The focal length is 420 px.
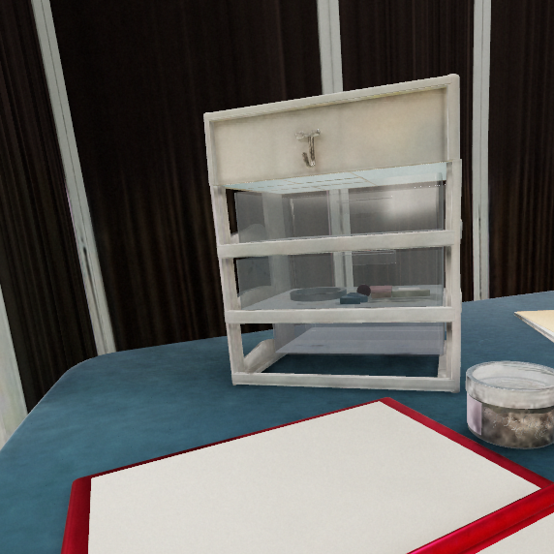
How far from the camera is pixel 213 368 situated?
0.47 meters

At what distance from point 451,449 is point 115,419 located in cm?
26.2

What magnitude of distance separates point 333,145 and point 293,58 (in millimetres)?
657

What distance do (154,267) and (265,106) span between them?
603mm

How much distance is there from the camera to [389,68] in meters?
1.00

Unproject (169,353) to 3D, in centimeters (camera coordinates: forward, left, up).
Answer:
(55.5, 13.3, -10.3)

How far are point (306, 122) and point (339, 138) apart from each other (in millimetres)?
31

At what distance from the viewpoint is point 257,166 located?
387mm

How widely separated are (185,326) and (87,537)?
73.3 cm

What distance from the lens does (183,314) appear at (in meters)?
0.92

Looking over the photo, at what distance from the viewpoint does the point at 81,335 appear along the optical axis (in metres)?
0.78

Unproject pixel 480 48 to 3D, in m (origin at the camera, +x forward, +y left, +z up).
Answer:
(1.164, -0.552, 0.598)

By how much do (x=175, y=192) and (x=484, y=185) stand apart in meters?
0.84

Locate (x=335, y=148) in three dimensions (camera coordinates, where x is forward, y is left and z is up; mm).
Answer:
(360, -51, 101)

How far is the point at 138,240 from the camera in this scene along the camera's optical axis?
3.000 feet

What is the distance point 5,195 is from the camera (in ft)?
1.68

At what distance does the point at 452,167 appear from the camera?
32.1 cm

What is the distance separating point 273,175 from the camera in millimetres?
382
